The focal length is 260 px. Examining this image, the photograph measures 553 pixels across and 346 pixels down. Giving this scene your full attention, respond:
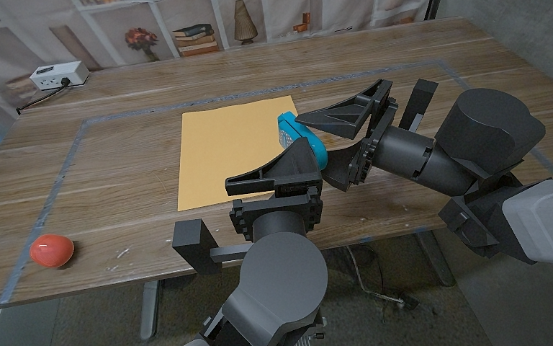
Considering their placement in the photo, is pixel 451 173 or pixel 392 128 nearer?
pixel 451 173

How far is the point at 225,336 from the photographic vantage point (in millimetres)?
208

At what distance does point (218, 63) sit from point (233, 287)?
100.1cm

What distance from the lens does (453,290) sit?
1.173 meters

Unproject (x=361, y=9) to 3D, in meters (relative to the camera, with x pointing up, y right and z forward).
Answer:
(0.556, 0.291, 0.875)

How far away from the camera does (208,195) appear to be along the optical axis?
535mm

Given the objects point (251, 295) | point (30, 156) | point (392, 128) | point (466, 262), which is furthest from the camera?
point (466, 262)

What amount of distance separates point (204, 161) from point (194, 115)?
171 millimetres

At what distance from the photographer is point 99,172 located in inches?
23.55

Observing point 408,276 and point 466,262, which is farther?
point 408,276

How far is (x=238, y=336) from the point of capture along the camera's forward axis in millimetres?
218

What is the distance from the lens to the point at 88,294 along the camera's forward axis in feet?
4.199

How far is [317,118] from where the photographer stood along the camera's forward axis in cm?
31.5

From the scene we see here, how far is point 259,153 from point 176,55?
551 mm

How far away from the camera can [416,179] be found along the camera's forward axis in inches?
12.17

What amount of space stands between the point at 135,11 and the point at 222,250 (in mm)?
816

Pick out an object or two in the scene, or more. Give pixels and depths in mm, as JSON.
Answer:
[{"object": "white power strip box", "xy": [57, 79], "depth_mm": 804}, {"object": "red ball", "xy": [60, 248], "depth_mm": 444}]

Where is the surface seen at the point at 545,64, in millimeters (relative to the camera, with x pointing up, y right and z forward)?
(293, 726, 693)
